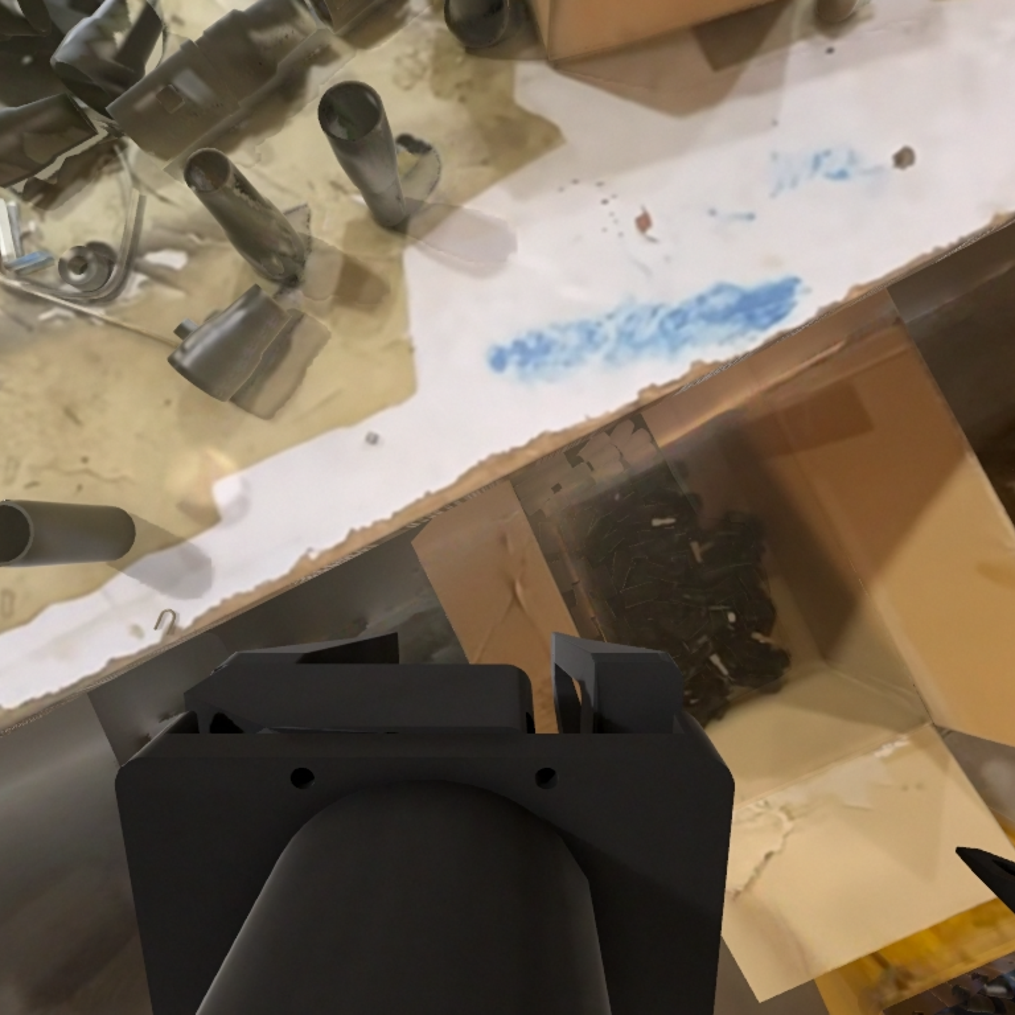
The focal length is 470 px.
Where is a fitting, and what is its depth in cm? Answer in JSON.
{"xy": [49, 531], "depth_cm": 16.2}
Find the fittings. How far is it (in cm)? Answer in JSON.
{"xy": [657, 522], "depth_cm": 62.0}
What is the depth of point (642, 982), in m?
0.084
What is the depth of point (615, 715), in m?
0.106
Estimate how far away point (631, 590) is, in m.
0.605
